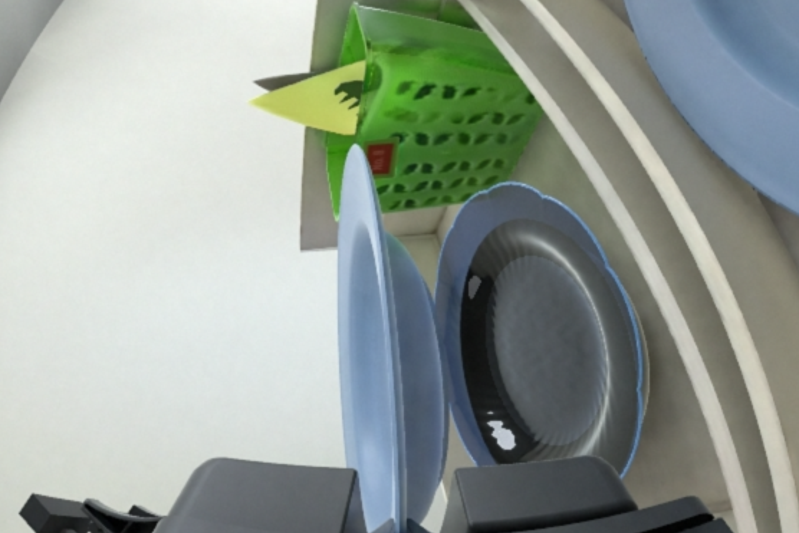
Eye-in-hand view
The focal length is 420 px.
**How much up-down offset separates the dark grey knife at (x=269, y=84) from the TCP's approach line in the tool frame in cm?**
Up by 19.1 cm

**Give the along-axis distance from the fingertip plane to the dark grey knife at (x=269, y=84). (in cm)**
About 24.1 cm

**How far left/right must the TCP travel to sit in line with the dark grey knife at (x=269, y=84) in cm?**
Left by 10.9 cm

